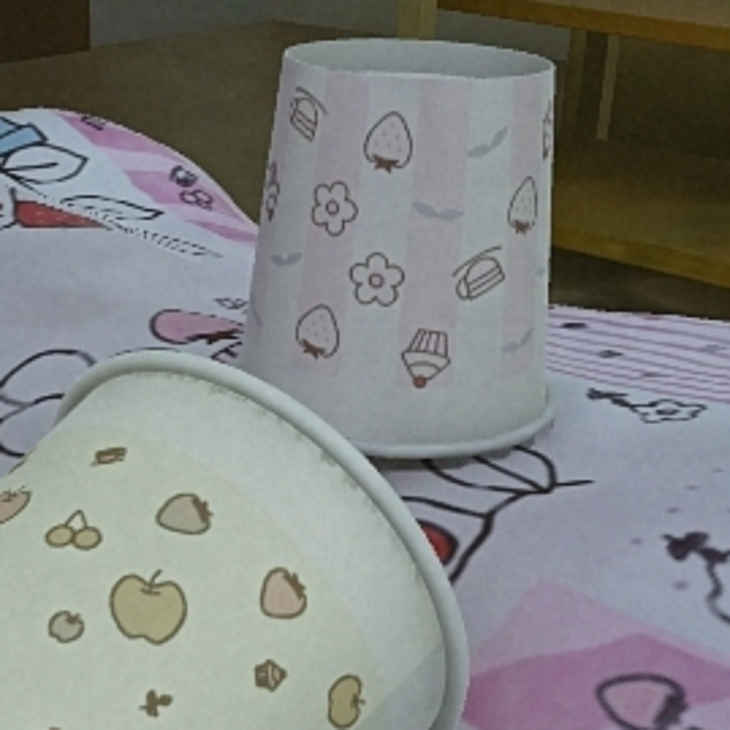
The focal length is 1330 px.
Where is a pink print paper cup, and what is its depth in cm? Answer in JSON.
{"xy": [457, 213], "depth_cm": 24.8}
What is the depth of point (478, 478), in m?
0.26
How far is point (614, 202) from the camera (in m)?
1.73
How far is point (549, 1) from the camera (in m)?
1.60
